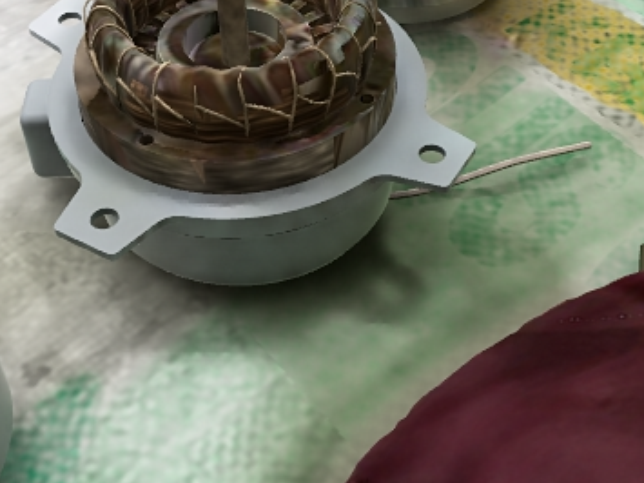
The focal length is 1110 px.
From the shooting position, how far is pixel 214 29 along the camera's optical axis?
0.349 meters

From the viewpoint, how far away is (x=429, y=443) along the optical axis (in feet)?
0.914

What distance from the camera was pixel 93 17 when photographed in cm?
31.8

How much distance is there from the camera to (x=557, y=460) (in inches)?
9.95

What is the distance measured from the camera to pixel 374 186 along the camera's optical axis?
32.5 cm

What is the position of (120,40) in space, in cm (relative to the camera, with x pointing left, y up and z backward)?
(5.6, 5.6, -30.6)

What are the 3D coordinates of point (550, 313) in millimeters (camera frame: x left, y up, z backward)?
(-65, -20, -313)

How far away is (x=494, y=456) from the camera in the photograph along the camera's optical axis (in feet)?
0.866

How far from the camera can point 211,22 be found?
0.347 metres

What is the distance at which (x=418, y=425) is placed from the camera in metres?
0.285

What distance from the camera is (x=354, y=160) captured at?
32.3 cm
